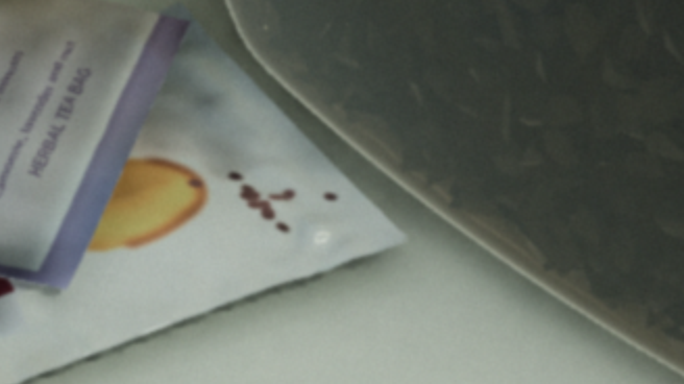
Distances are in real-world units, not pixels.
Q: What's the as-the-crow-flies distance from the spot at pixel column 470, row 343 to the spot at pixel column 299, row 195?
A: 4 cm
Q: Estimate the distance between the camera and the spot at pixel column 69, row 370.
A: 75 cm
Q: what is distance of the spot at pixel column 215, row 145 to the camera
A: 79 cm
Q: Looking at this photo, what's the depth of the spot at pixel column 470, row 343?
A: 76 cm
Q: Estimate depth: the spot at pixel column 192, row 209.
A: 77 cm
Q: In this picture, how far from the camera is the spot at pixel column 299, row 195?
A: 78 cm
